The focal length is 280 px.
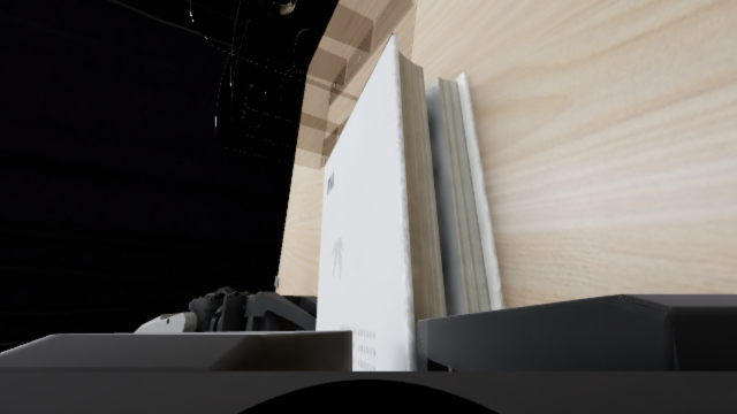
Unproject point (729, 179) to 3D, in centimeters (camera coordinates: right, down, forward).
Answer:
(8.9, -0.7, 6.8)

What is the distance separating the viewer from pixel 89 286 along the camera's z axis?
1.35 meters

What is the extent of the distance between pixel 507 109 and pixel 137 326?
201.4 cm

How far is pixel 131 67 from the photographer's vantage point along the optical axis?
49.72 inches

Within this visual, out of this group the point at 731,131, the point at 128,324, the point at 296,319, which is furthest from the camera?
the point at 128,324

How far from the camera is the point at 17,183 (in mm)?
1153

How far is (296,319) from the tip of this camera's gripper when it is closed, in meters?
0.17

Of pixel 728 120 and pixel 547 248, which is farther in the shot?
pixel 547 248

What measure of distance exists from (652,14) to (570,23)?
2.8 cm

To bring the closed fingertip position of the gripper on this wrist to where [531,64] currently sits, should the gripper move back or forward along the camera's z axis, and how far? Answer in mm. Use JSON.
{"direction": "forward", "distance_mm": 34}

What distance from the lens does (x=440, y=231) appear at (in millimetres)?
136

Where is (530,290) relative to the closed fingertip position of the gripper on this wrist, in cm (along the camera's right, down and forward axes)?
(5.8, -1.2, 2.0)

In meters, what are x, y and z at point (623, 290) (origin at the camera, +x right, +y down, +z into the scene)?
(0.077, 0.025, 0.083)

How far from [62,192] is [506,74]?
5.765 feet

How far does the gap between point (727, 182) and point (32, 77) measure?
191.3cm

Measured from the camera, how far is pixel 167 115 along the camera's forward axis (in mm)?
1327

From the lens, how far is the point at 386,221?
0.11 m

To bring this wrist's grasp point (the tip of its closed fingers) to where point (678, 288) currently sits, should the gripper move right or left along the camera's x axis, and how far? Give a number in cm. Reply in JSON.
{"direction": "right", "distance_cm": 7.7}

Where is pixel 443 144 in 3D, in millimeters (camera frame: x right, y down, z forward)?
(39, -33, 144)

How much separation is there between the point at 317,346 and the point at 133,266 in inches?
69.48

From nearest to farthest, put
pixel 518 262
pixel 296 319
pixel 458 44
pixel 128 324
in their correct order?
pixel 518 262
pixel 458 44
pixel 296 319
pixel 128 324

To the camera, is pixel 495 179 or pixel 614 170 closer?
pixel 614 170

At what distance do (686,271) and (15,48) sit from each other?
1961 mm

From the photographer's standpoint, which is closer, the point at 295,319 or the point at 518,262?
the point at 518,262

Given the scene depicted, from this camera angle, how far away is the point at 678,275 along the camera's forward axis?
0.241 feet

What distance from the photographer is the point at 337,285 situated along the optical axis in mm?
167

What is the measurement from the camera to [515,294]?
0.373 ft
